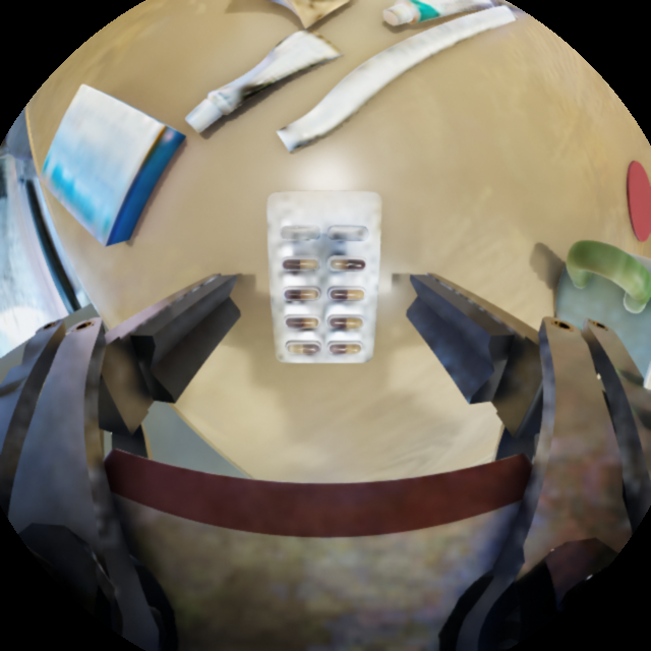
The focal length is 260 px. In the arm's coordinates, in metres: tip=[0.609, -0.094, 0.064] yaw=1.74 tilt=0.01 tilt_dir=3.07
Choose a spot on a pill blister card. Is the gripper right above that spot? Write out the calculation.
Pill blister card: at (339, 295)
Going straight down, the gripper lands at: (323, 278)
Offset right in the picture: about 0.009 m
Offset up in the picture: about -0.009 m
Picture right, in the arm's axes = (cos(yaw), sin(yaw)) = (cos(1.74), sin(1.74)) = (-0.168, 0.986)
Picture up, in the arm's axes = (-sin(yaw), cos(yaw)) = (-0.986, -0.168)
Move = offset right * picture right + offset up * picture up = 0.009 * (-0.168, 0.986) + (-0.009) * (-0.986, -0.168) = (0.007, 0.010) m
Target = tip + move = (0.609, -0.094) + (0.007, 0.010) = (0.616, -0.084) m
Distance to move = sqrt(0.007^2 + 0.010^2) = 0.012 m
Lined up (within 0.02 m)? 0.012 < 0.02, so yes
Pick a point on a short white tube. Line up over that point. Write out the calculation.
Short white tube: at (284, 56)
Going straight down, the gripper lands at: (323, 278)
Offset right in the picture: about -0.021 m
Offset up in the picture: about 0.132 m
Picture right, in the arm's axes = (cos(yaw), sin(yaw)) = (cos(1.74), sin(1.74)) = (-0.168, 0.986)
Picture up, in the arm's axes = (-sin(yaw), cos(yaw)) = (-0.986, -0.168)
Move = offset right * picture right + offset up * picture up = -0.021 * (-0.168, 0.986) + 0.132 * (-0.986, -0.168) = (-0.127, -0.043) m
Target = tip + move = (0.609, -0.094) + (-0.127, -0.043) = (0.482, -0.137) m
Distance to move = sqrt((-0.127)^2 + (-0.043)^2) = 0.134 m
Lined up before moving (within 0.02 m)? 0.134 >= 0.02, so no
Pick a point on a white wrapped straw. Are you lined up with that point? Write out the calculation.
White wrapped straw: at (373, 71)
Going straight down, the gripper lands at: (323, 278)
Offset right in the picture: about 0.027 m
Offset up in the picture: about 0.121 m
Picture right, in the arm's axes = (cos(yaw), sin(yaw)) = (cos(1.74), sin(1.74)) = (-0.168, 0.986)
Picture up, in the arm's axes = (-sin(yaw), cos(yaw)) = (-0.986, -0.168)
Move = offset right * picture right + offset up * picture up = 0.027 * (-0.168, 0.986) + 0.121 * (-0.986, -0.168) = (-0.124, 0.006) m
Target = tip + move = (0.609, -0.094) + (-0.124, 0.006) = (0.485, -0.088) m
Distance to move = sqrt((-0.124)^2 + 0.006^2) = 0.124 m
Lined up (within 0.02 m)? 0.124 >= 0.02, so no
